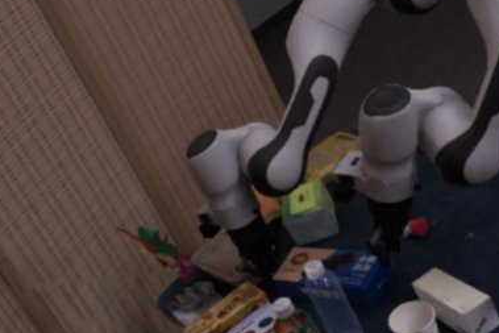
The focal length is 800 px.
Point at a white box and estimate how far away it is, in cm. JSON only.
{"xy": [477, 316], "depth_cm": 126.1}
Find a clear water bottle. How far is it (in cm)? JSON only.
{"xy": [325, 298], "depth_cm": 133.4}
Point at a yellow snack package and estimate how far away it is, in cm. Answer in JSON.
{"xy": [232, 306], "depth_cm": 155.8}
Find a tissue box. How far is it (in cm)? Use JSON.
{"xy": [300, 213], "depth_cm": 167.6}
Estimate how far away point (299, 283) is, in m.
1.528
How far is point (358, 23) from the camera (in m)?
1.405
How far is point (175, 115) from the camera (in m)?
2.086
